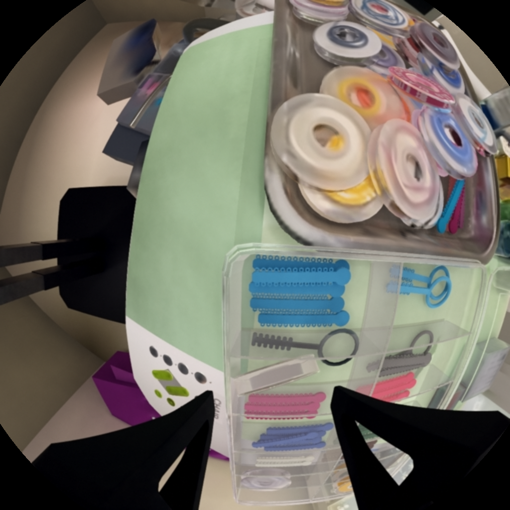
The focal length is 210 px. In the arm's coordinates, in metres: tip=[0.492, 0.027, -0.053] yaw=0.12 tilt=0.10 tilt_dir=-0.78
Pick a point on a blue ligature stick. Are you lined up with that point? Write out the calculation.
Blue ligature stick: pixel (258, 303)
Where the gripper would land: (271, 386)
Gap right in the picture ≈ -0.004 m
Gap up in the picture ≈ 0.035 m
Picture right, in the arm's axes = (cos(yaw), sin(yaw)) = (cos(0.12), sin(0.12)) = (0.993, 0.120)
Picture up, in the arm's axes = (-sin(yaw), cos(yaw)) = (-0.120, 0.993)
Move = gap right * picture right + gap up * picture up = -0.004 * (0.993, 0.120) + 0.035 * (-0.120, 0.993) = (-0.008, 0.034) m
New position = tip + move = (0.492, 0.027) + (-0.008, 0.034) = (0.484, 0.061) m
Length of the move = sqrt((-0.008)^2 + 0.034^2) = 0.035 m
Lined up (within 0.02 m)? 0.035 >= 0.02, so no
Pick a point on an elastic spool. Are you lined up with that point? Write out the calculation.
Elastic spool: pixel (407, 194)
Where the gripper would land: (271, 386)
Gap right in the picture ≈ 0.071 m
Gap up in the picture ≈ 0.099 m
Picture right, in the arm's axes = (cos(yaw), sin(yaw)) = (cos(0.12), sin(0.12)) = (0.993, 0.120)
Picture up, in the arm's axes = (-sin(yaw), cos(yaw)) = (-0.120, 0.993)
Move = gap right * picture right + gap up * picture up = 0.071 * (0.993, 0.120) + 0.099 * (-0.120, 0.993) = (0.059, 0.107) m
New position = tip + move = (0.492, 0.027) + (0.059, 0.107) = (0.551, 0.134) m
Length of the move = sqrt(0.059^2 + 0.107^2) = 0.122 m
Lined up (within 0.02 m)? 0.122 >= 0.02, so no
